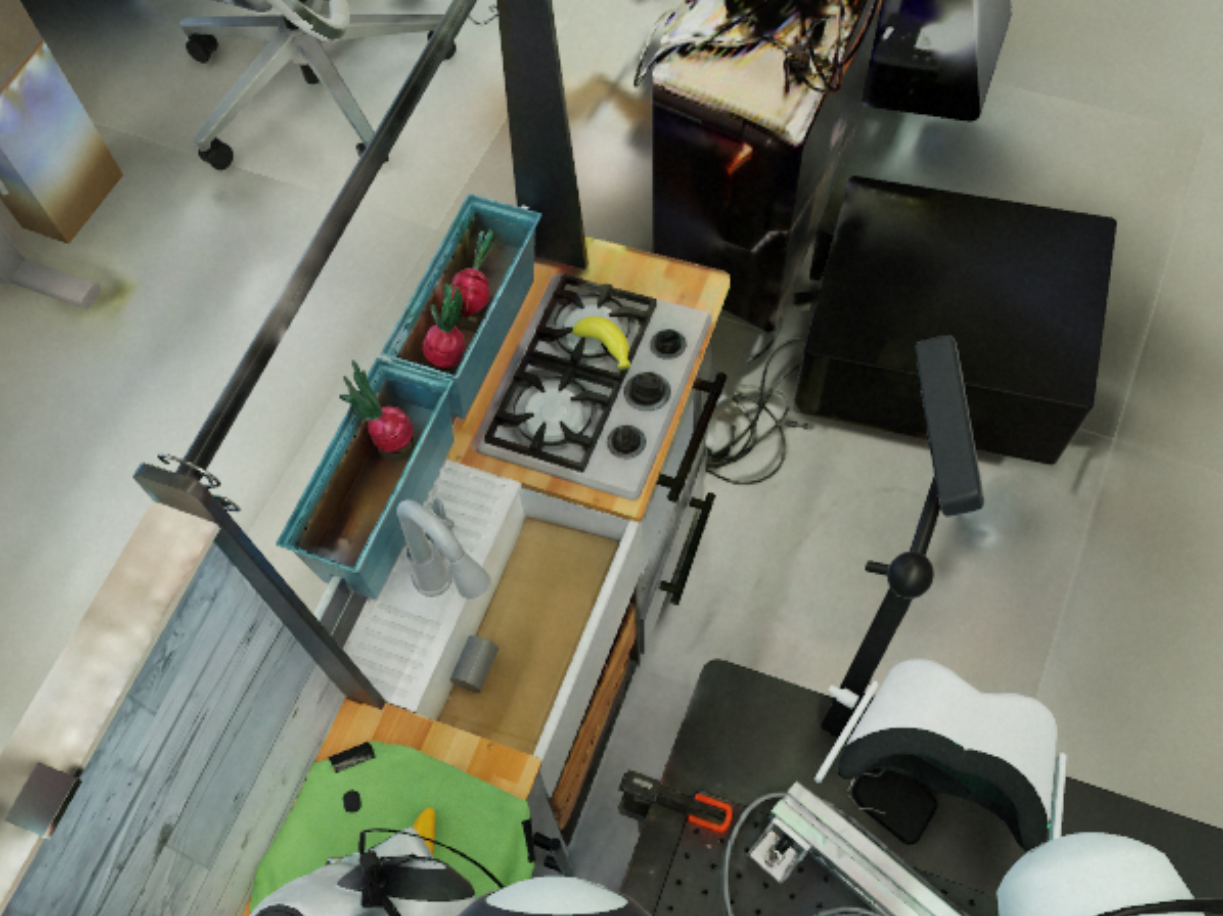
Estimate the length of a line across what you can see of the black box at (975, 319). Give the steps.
Actual size: about 47.7 cm
Edges: (820, 287), (1100, 345)
Size in the image = sqrt((1100 - 820)^2 + (345 - 287)^2) = 286 px
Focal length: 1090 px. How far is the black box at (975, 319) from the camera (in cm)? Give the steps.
Distance from the camera = focal length * actual size / size in the image = 1090 * 47.7 / 286 = 181.8 cm
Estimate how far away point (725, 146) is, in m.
1.804
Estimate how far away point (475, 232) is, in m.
1.406
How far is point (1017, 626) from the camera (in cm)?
184.8
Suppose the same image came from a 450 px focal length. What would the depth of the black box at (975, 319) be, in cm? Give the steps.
Distance from the camera = focal length * actual size / size in the image = 450 * 47.7 / 286 = 75.1 cm
